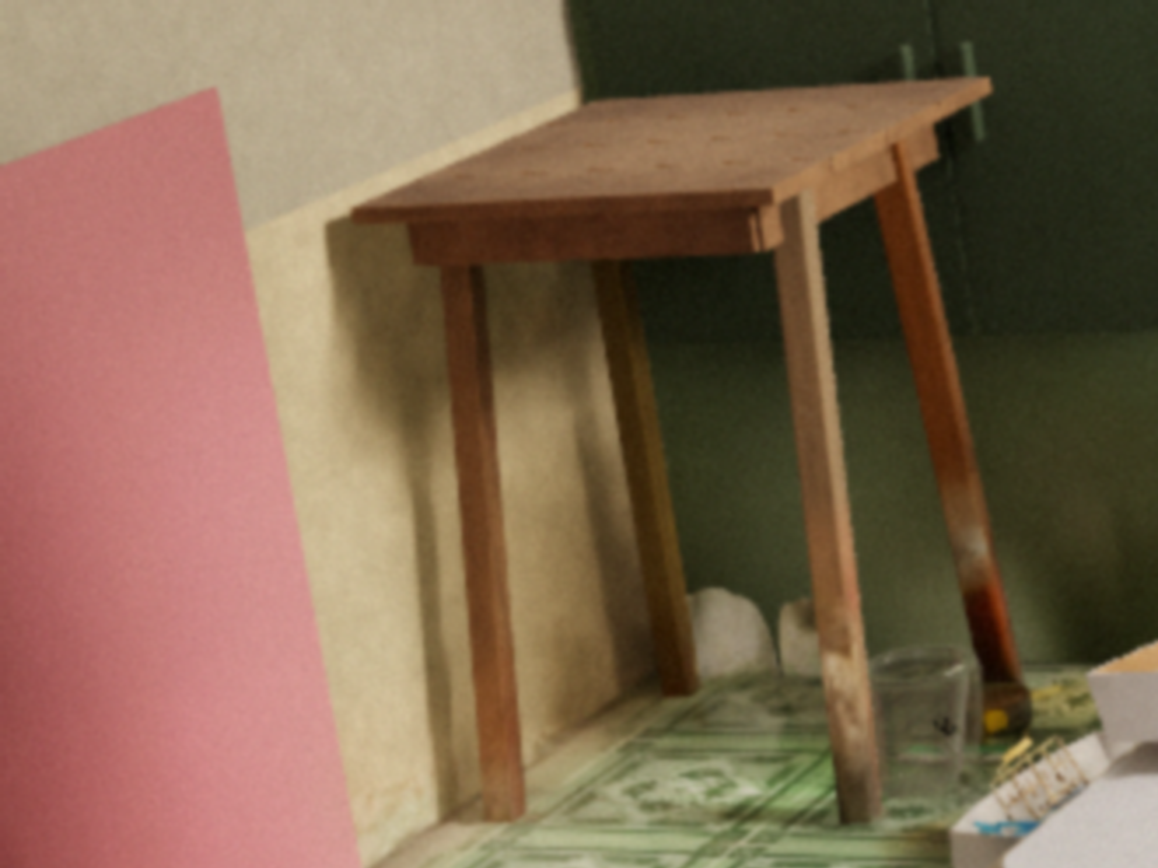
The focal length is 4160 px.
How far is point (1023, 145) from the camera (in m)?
4.94
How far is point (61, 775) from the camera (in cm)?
425.3
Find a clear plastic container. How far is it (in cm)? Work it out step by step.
Location: (946, 733)
Edges: (923, 644), (923, 797)
Apparent span = 797 - 644 = 153 px
Actual span ~ 18.3 cm
Distance from the camera = focal length * actual span / apparent span = 4160 * 18.3 / 153 = 497.6 cm
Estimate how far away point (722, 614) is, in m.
5.24
